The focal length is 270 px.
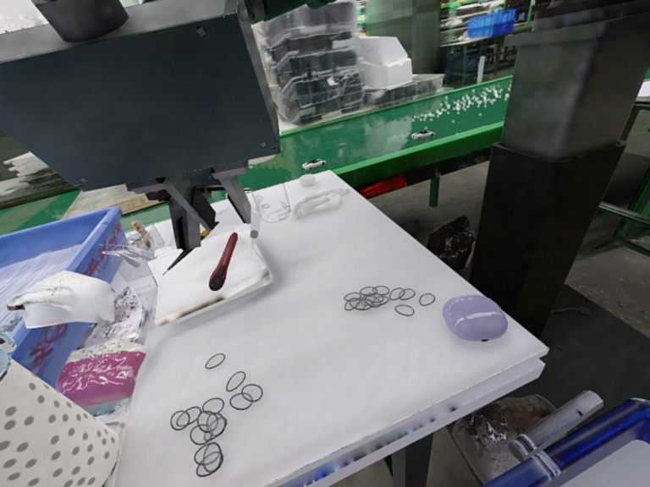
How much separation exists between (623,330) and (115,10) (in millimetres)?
1137

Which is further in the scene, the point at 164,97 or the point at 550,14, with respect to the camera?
the point at 550,14

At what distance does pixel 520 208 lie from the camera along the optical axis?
497mm

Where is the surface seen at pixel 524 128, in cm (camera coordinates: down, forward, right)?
(-19.4, 45.6, 33.5)

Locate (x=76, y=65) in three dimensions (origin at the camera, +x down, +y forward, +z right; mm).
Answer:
(-89, 135, -124)

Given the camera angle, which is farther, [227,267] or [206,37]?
[227,267]

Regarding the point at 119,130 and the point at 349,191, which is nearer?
the point at 119,130

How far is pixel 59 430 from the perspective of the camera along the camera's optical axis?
0.645 feet

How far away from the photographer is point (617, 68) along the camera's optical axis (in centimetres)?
36.3

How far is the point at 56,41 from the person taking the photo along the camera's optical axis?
13.6 centimetres

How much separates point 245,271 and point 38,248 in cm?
48.5

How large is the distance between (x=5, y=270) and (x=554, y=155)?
971 millimetres

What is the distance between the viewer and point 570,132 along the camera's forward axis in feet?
1.31

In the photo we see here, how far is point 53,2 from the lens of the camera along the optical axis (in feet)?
0.39

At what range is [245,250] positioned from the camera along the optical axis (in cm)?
40.4

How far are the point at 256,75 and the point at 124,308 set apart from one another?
38.2 centimetres

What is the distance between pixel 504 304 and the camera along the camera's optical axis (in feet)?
2.01
